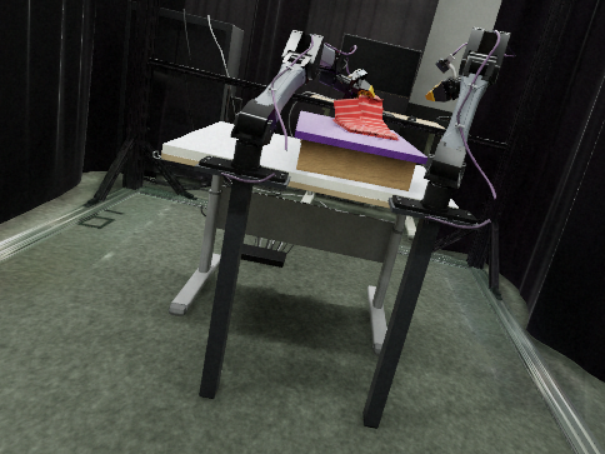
The shirt at (354,123) sits 1.22 m from the camera.
The board at (361,163) sits 1.04 m from the camera.
Point (85,235) sits 1.84 m from the camera.
Point (273,382) sits 1.25 m from the camera.
Point (13,31) sits 1.55 m from the camera.
Point (304,88) sits 3.10 m from the camera.
